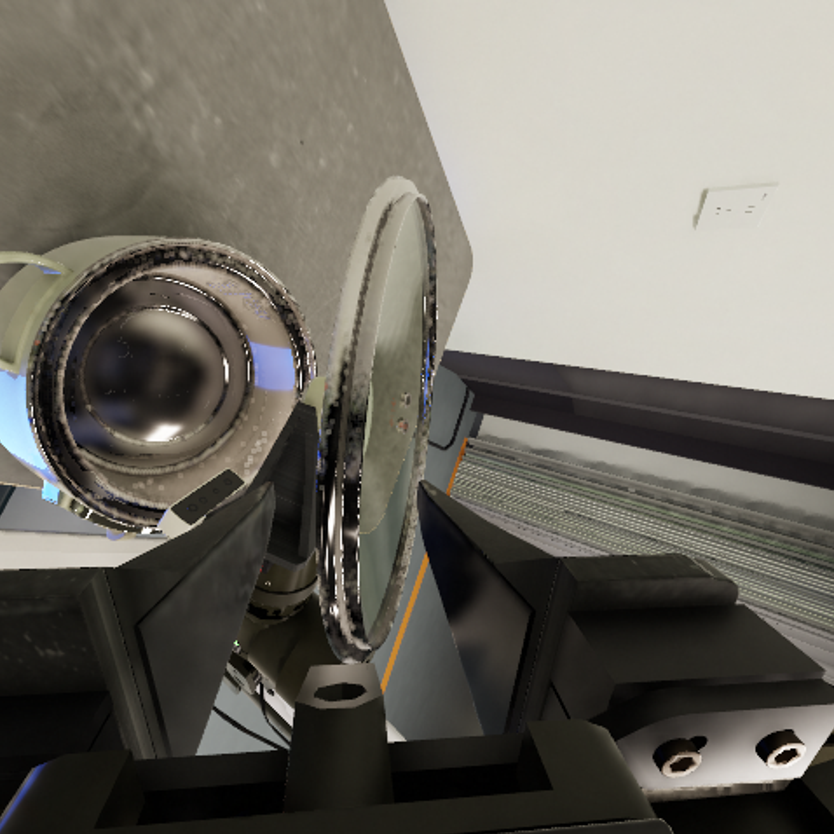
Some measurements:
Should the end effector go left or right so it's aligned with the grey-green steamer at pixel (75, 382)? Relative to my fingers, the grey-green steamer at pixel (75, 382) is on my left.
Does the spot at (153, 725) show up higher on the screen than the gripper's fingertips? No.
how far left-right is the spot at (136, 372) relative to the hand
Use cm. Measured left/right from the fingertips, the spot at (136, 372) sits 19.2cm to the left.
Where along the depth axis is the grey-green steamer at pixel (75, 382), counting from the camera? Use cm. From the viewpoint of this photo, the grey-green steamer at pixel (75, 382) is 29.9cm away.
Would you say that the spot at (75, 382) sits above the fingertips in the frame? Yes.
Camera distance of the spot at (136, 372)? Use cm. In this image, the depth of the spot at (136, 372) is roughly 33.3cm.
